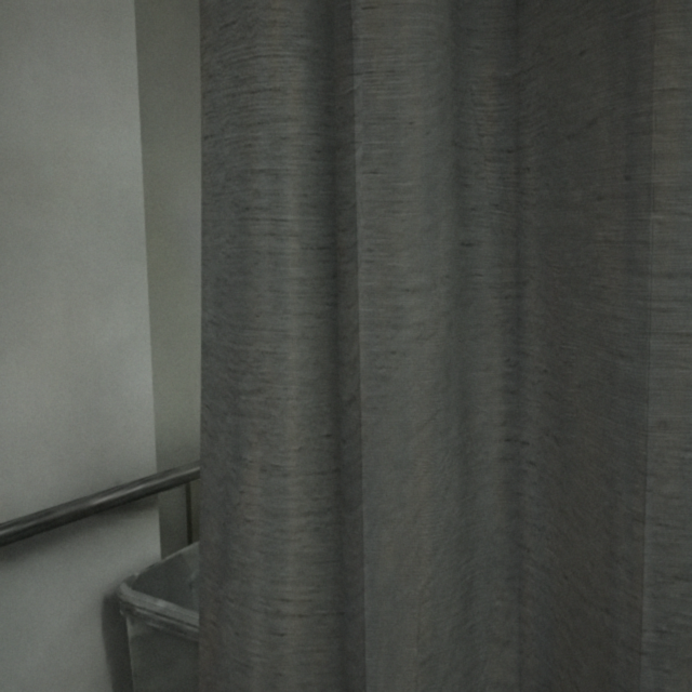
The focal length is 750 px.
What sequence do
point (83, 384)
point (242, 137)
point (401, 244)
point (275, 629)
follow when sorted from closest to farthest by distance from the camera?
point (401, 244) → point (242, 137) → point (275, 629) → point (83, 384)

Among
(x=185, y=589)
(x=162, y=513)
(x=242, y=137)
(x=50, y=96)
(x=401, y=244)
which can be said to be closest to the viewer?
(x=401, y=244)

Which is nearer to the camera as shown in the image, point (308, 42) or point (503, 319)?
point (308, 42)

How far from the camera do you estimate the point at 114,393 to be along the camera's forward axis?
1.479 metres

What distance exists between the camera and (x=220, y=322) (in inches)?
22.53

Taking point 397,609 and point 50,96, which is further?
point 50,96

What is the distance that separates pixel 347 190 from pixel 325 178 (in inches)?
1.67

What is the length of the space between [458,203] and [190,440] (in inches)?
66.21

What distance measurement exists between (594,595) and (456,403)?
15.4 centimetres

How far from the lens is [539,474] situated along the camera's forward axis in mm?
547

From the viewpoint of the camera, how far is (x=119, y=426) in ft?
4.907

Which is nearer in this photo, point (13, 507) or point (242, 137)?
point (242, 137)

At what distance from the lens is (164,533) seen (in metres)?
2.042

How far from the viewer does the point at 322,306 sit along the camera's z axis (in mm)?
549

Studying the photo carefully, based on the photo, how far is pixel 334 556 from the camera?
58.6 cm

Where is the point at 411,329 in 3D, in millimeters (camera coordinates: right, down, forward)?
(44, -11, 507)

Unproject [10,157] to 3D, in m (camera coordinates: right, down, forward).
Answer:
(-0.567, -0.319, 1.274)

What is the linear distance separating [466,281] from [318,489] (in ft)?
0.627

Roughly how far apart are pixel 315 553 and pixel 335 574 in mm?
26

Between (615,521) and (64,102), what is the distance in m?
1.246

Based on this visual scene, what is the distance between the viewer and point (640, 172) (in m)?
0.391

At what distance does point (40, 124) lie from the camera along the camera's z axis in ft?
4.306

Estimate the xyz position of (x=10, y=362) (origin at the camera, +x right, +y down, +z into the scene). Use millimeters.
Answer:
(-580, 29, 1302)
